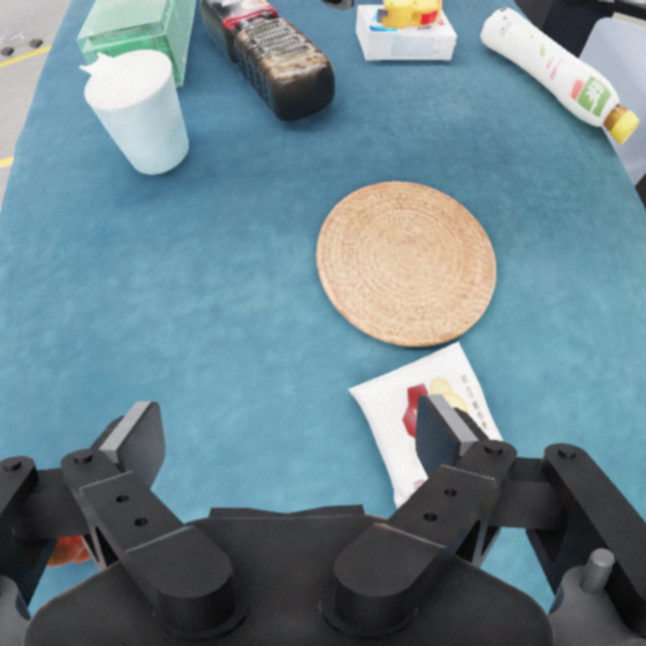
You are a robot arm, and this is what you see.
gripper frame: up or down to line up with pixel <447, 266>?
Up.
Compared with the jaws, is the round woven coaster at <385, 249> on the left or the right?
Right.
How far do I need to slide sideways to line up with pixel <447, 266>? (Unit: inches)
Right 5.2 inches.
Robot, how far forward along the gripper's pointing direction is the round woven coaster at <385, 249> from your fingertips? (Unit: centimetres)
Approx. 23.7 centimetres.
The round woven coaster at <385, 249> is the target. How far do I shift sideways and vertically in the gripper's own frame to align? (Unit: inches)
Right 3.1 inches, up 1.7 inches.
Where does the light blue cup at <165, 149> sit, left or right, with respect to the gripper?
Left.
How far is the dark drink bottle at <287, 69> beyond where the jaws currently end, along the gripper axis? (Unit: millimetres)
Approx. 279 millimetres.
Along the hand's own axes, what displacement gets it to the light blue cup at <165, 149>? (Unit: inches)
Left 4.6 inches, up 5.4 inches, forward 11.0 inches.
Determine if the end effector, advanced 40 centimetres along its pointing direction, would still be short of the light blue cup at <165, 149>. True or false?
False.
